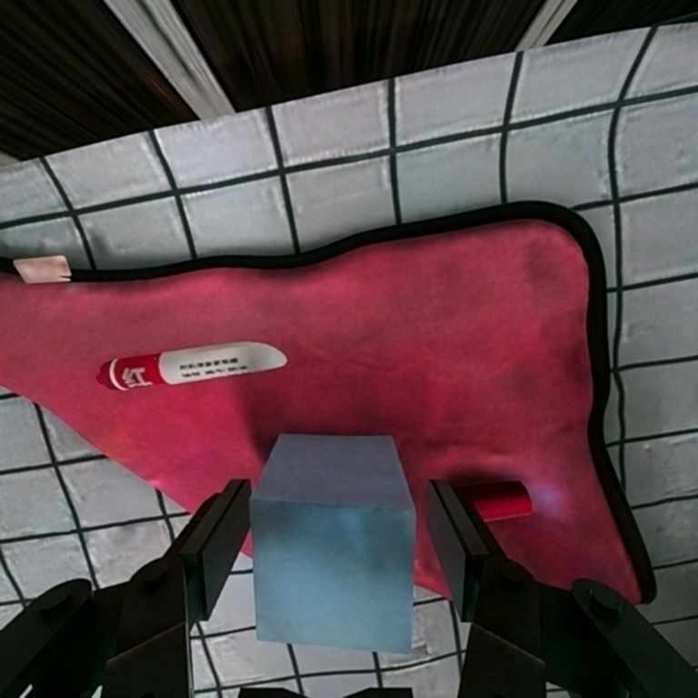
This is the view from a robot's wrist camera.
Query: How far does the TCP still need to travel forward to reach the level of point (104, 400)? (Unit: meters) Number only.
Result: 0.013
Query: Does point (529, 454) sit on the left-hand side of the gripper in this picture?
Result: no
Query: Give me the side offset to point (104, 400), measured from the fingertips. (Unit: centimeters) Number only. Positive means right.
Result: -10.4
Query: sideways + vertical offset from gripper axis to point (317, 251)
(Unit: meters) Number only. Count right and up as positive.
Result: -0.009, 0.100
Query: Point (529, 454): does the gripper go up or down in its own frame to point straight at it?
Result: up
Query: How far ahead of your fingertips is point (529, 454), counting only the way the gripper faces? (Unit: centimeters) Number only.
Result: 1.5
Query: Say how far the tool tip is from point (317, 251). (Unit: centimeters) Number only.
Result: 10.2
